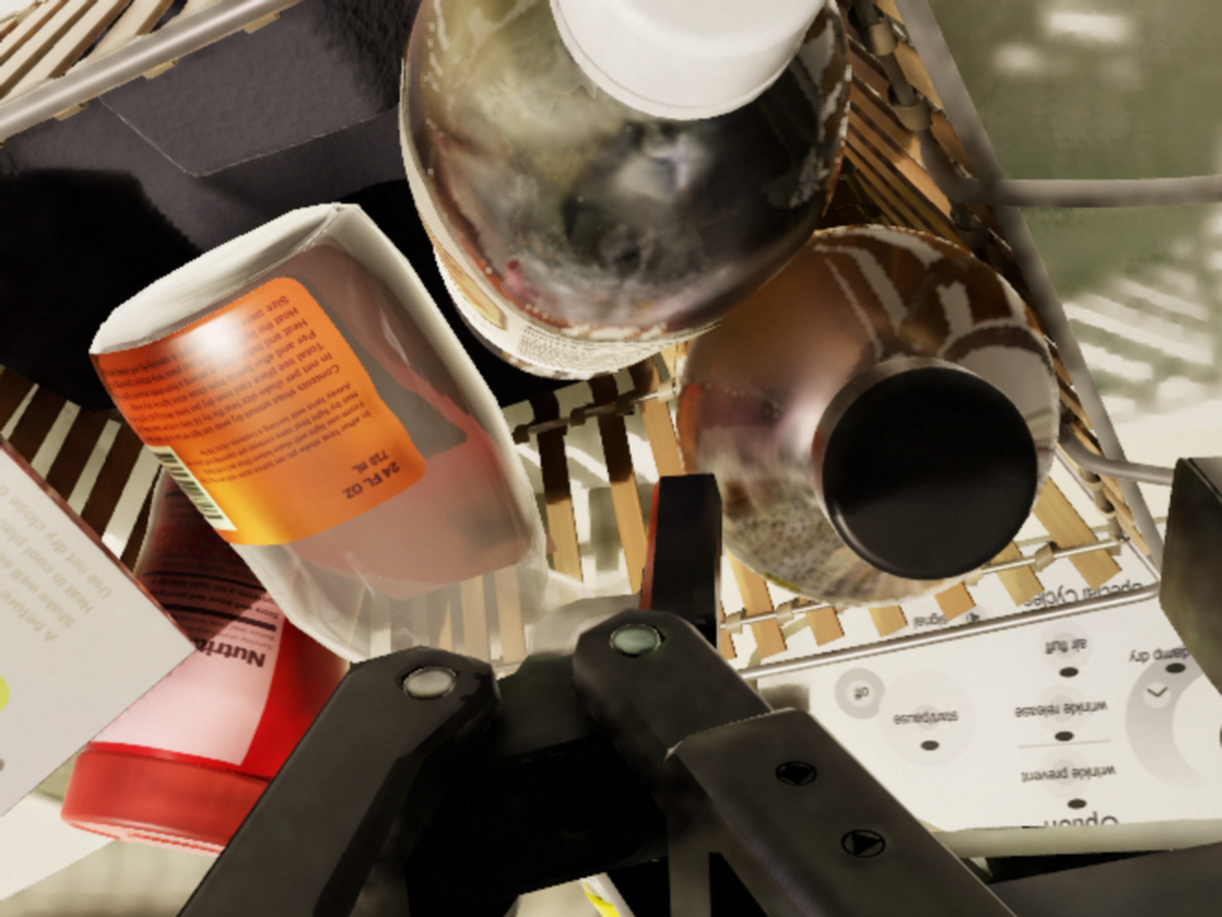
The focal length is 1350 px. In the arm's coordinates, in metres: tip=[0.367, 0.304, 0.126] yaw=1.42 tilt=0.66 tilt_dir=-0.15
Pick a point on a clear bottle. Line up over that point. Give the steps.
Clear bottle: at (289, 430)
Spot straight below the gripper: (884, 62)
Error right in the picture ≈ -0.121 m
Error up in the picture ≈ -0.108 m
Picture right, in the arm's axes = (cos(yaw), sin(yaw)) = (cos(1.42), sin(1.42)) = (0.150, 0.989)
Picture up, in the arm's axes = (-sin(yaw), cos(yaw)) = (-0.989, 0.150)
Move = error right × picture right + error up × picture up = -0.121 × (0.150, 0.989) + (-0.108) × (-0.989, 0.150) = (0.089, -0.136) m
Target = tip + move = (0.367, 0.304) + (0.089, -0.136) = (0.456, 0.168) m
Distance to move = √(0.089² + (-0.136)²) = 0.163 m
Lined up to begin with (within 0.02 m)? 0.163 ≥ 0.02, so no
